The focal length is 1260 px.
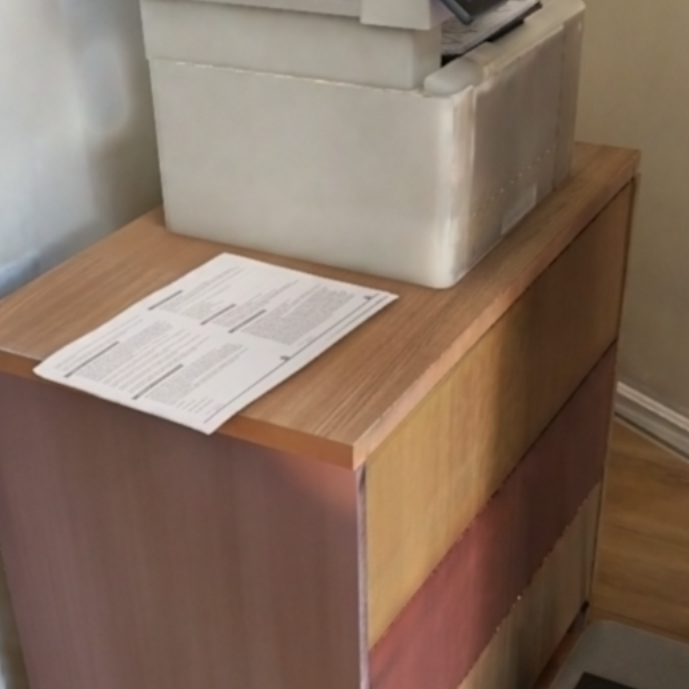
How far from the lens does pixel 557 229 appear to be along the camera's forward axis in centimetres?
138.7

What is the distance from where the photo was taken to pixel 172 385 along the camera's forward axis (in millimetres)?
1098

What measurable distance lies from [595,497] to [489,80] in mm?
749

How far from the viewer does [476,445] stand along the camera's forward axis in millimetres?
1289

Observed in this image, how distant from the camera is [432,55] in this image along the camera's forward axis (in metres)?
1.222

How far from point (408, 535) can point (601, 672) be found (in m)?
0.508

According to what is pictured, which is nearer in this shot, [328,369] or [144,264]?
[328,369]

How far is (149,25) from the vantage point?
1.311m

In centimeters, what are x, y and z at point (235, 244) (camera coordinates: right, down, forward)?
(-11.9, -10.7, 137.4)

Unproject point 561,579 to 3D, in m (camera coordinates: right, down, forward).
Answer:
(0.299, 0.324, 1.727)

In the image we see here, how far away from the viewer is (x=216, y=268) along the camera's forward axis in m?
1.314

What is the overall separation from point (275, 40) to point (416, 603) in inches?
22.24

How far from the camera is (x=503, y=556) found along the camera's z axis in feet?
4.778

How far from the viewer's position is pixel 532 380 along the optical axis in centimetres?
140.7

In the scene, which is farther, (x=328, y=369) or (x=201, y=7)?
(x=201, y=7)

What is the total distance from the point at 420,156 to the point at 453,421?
25.3 cm
